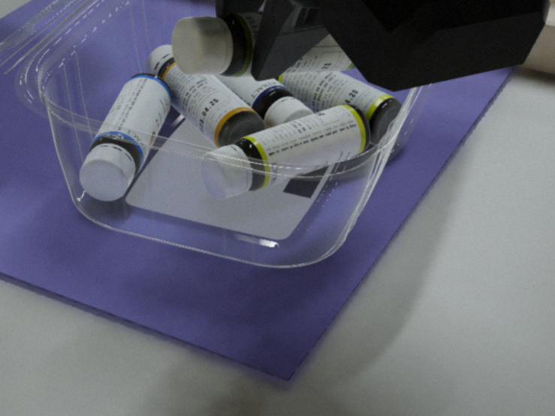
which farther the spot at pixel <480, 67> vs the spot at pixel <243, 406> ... spot at pixel <243, 406>
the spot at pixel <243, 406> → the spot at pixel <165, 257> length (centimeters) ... 8.7
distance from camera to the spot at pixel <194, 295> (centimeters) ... 46.4
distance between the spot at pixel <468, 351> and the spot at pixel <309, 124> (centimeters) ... 13.0
